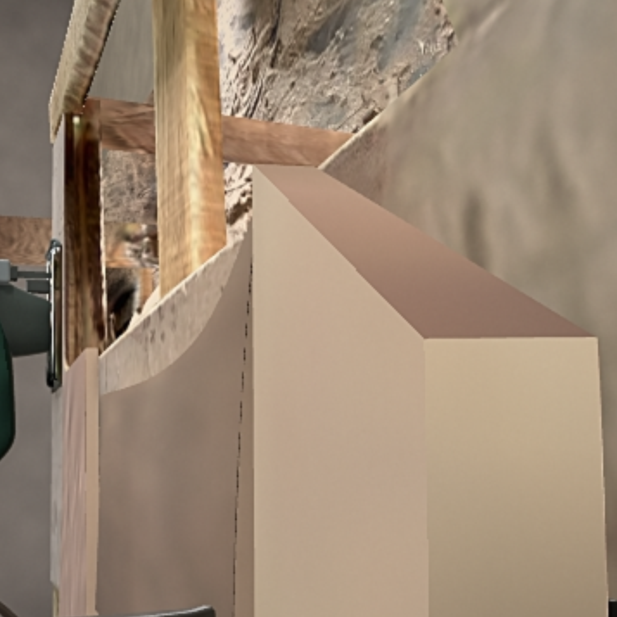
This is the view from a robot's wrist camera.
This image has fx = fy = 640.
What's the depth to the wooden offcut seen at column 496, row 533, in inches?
2.2 in
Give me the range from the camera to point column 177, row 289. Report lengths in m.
0.286 m
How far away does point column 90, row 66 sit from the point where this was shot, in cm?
59.5 cm
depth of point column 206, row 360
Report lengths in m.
0.221 m
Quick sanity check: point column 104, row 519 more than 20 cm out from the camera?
Yes
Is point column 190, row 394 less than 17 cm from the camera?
No
